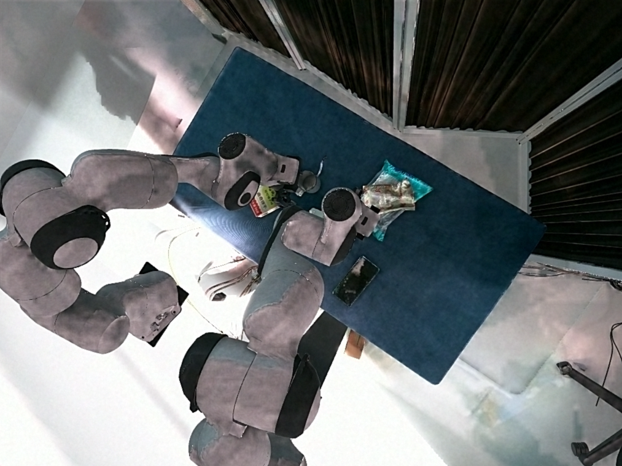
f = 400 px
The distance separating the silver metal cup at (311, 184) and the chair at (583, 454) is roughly 5.7 ft.
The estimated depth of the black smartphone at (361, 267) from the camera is 4.3 ft.
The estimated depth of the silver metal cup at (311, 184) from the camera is 4.5 ft.
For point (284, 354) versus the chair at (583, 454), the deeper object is the chair at (583, 454).
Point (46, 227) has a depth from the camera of 2.0 ft.
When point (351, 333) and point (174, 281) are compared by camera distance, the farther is point (351, 333).
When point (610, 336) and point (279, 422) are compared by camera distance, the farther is point (610, 336).
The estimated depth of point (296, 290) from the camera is 2.1 ft.
